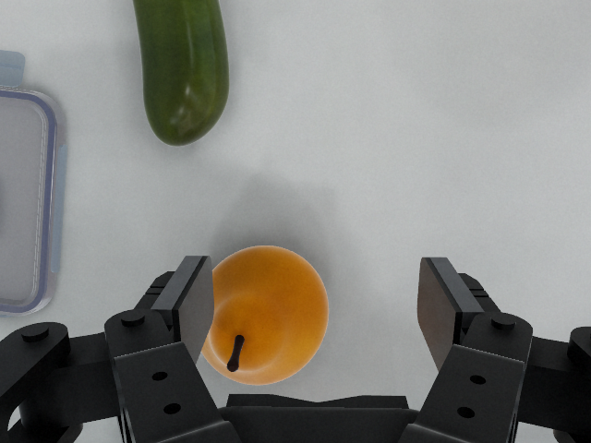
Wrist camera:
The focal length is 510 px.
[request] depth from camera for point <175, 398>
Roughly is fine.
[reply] Point <175, 398> sits about 8 cm away.
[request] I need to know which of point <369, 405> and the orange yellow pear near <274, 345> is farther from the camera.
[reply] I think the orange yellow pear near <274, 345>.
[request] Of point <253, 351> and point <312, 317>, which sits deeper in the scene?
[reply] Point <312, 317> is further away.
